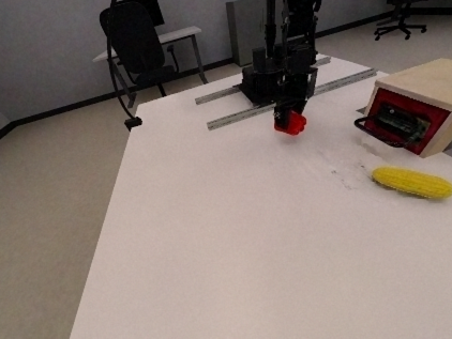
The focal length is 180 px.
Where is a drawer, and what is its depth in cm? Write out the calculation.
Pixel: (395, 125)
Edge pixels: (392, 146), (409, 97)
Span in the image = √((409 − 392)² + (146 − 97)²) = 52 px
True span ≈ 9.7 cm
Depth = focal length × true span ÷ span in the image = 180 × 9.7 ÷ 52 = 33.6 cm
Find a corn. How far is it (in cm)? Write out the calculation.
Pixel: (400, 175)
Edge pixels: (410, 192), (415, 171)
Span in the image = √((415 − 410)² + (192 − 171)²) = 22 px
True span ≈ 3.4 cm
Depth = focal length × true span ÷ span in the image = 180 × 3.4 ÷ 22 = 27.8 cm
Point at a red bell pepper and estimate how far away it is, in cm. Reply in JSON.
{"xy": [296, 120], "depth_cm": 35.8}
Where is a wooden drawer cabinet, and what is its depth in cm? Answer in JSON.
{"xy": [426, 81], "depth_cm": 31.2}
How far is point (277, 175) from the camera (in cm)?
36.2
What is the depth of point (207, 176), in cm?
40.0
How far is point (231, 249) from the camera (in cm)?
27.7
